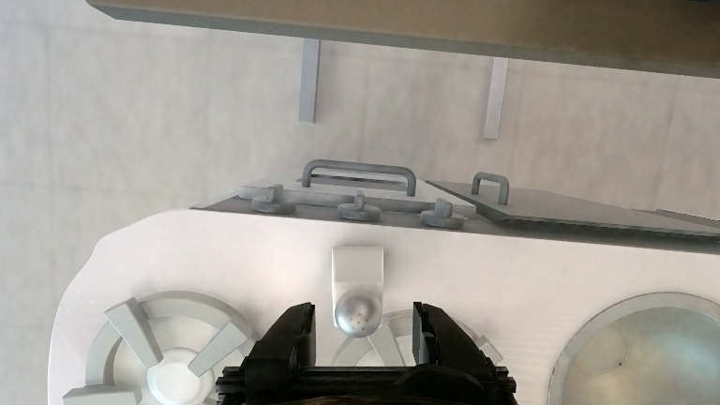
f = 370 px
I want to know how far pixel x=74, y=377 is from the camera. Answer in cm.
27.1

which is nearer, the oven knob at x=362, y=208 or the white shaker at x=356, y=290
white shaker

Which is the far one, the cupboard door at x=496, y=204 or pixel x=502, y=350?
cupboard door at x=496, y=204

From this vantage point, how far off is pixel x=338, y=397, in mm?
104

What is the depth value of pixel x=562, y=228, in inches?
13.9

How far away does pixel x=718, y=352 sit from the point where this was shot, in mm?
292

